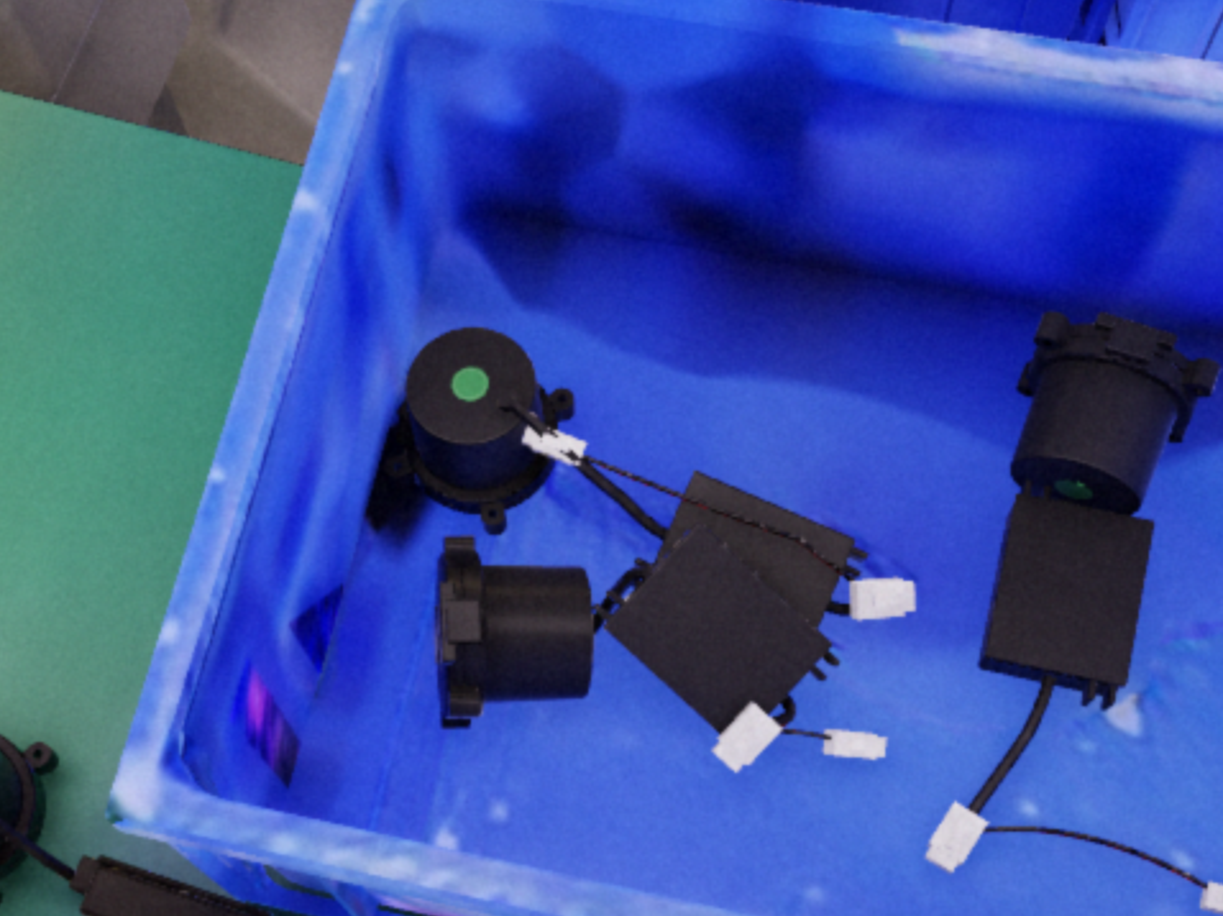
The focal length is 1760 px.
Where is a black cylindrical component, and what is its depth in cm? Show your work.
Position in the image: (492, 415)
Edge pixels: (404, 388), (877, 619)
Size in pixels = sqrt((877 - 404)**2 + (619 - 388)**2) = 526 px
Real size ~ 21.7 cm
Distance = focal length * real size / size in pixels = 1760 * 21.7 / 526 = 72.6 cm
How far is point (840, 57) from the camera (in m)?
0.67
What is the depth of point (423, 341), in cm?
81.2
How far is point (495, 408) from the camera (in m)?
0.73
